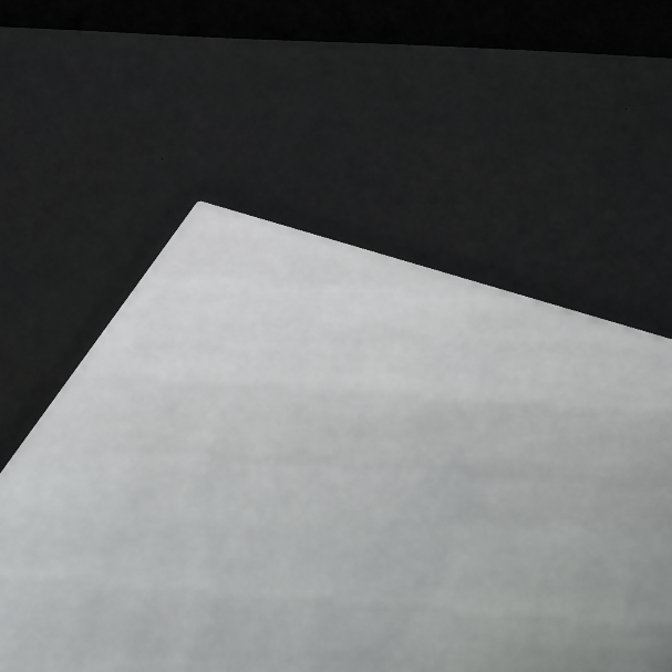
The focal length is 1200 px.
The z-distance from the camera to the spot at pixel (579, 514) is 18.6 cm.
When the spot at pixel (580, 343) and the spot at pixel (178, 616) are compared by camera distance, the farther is the spot at pixel (580, 343).
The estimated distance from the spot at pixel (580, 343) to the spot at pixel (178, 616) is 8.3 cm.
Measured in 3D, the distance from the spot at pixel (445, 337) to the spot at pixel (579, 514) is 4.2 cm.
